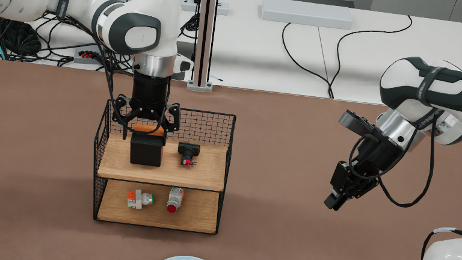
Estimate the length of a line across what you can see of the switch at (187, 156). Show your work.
Actual size ≈ 5.5 cm
Edge pixels: (186, 165), (189, 143)
Size in the image = sqrt((189 - 186)^2 + (165 - 143)^2) = 22 px
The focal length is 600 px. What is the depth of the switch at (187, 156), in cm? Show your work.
Depth = focal length * actual size / size in the image = 600 * 5.5 / 22 = 150.0 cm
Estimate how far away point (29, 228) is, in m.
1.423
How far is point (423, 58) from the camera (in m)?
2.326
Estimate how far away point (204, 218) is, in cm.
149.4
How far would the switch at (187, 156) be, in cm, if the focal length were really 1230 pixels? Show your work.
Depth = focal length * actual size / size in the image = 1230 * 5.5 / 22 = 307.5 cm
